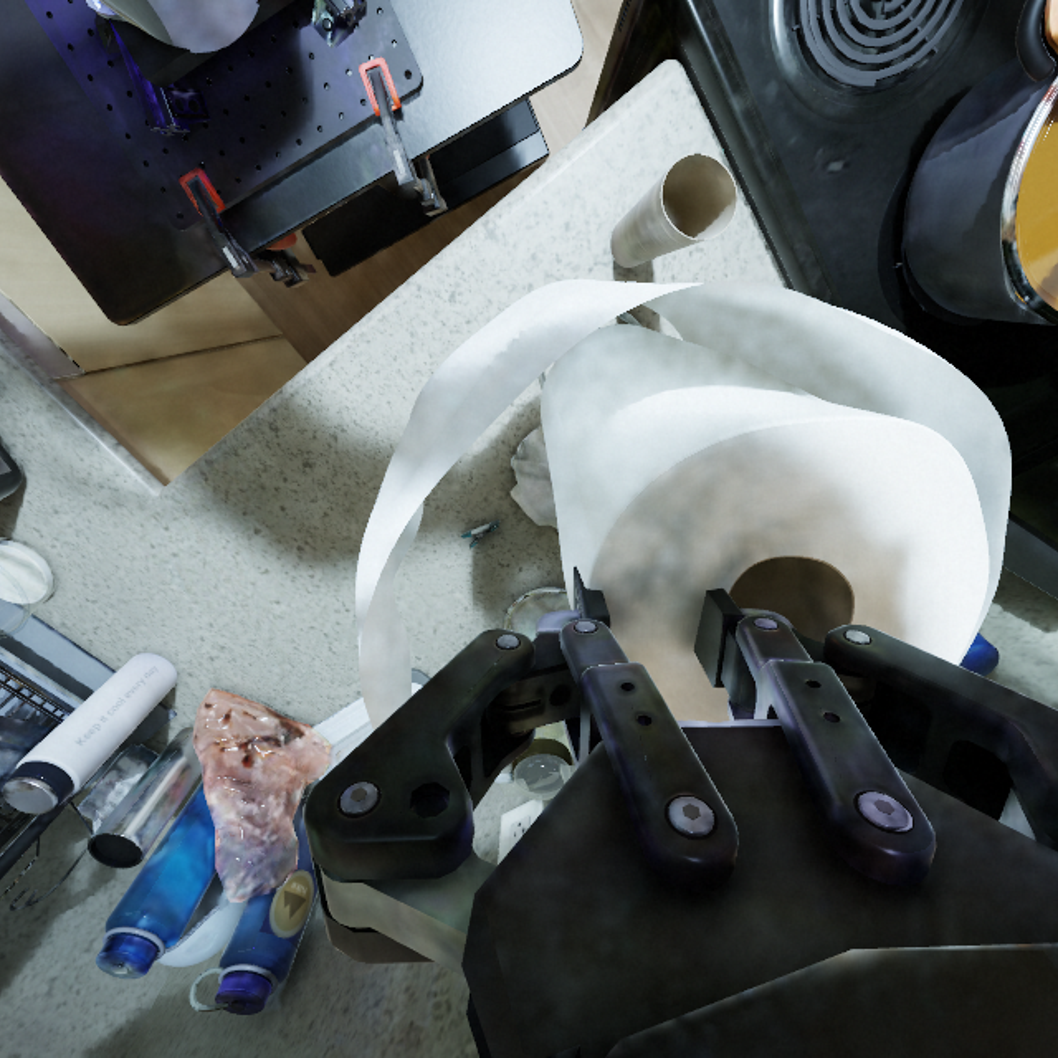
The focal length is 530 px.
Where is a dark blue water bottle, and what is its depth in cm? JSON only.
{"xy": [265, 969], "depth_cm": 70.1}
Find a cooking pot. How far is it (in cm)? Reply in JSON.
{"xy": [984, 128], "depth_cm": 41.4}
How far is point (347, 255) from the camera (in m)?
1.269
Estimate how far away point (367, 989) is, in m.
0.654
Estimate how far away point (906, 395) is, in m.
0.161
